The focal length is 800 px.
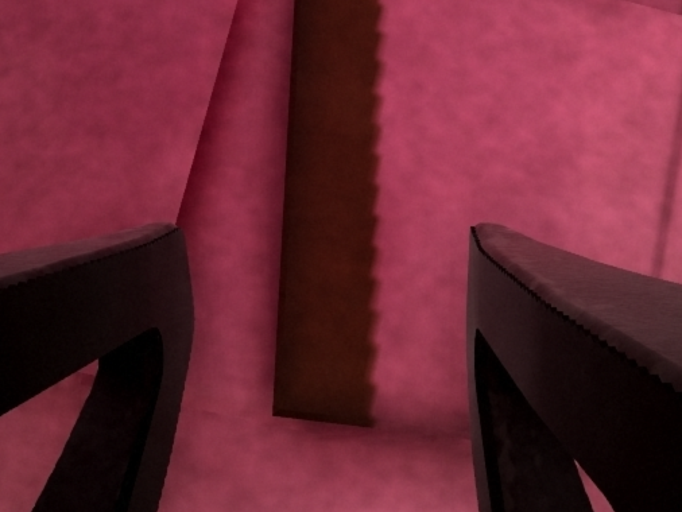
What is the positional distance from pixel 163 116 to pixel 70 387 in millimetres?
46

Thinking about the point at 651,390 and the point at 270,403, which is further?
the point at 270,403

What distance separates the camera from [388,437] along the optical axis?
12.7 cm

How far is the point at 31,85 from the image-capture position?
14.0 centimetres

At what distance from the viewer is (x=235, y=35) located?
0.14 metres

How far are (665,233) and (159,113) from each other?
8.5cm

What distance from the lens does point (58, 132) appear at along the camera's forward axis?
13.6 cm

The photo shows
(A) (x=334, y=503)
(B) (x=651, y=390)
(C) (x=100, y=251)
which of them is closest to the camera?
(B) (x=651, y=390)

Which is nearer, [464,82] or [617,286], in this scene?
[617,286]

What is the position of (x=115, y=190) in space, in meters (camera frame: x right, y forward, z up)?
(-0.036, 0.130, 0.010)

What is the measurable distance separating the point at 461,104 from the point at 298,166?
2.9 centimetres

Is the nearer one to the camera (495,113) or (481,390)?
(481,390)

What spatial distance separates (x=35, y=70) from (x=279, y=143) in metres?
0.04

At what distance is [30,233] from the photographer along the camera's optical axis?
133mm

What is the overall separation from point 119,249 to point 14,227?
69 mm

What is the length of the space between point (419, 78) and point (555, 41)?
0.03 m

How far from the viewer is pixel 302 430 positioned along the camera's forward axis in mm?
127

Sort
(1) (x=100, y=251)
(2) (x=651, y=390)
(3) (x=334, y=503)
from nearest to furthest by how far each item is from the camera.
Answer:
1. (2) (x=651, y=390)
2. (1) (x=100, y=251)
3. (3) (x=334, y=503)

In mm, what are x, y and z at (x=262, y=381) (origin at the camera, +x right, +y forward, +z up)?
(-12, 127, -20)

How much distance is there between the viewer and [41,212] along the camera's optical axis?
133mm

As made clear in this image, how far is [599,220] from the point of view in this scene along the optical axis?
0.13 m

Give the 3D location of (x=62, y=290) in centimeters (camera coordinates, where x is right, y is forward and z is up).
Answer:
(-2.1, 6.1, -0.3)

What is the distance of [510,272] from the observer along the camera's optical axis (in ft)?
0.21
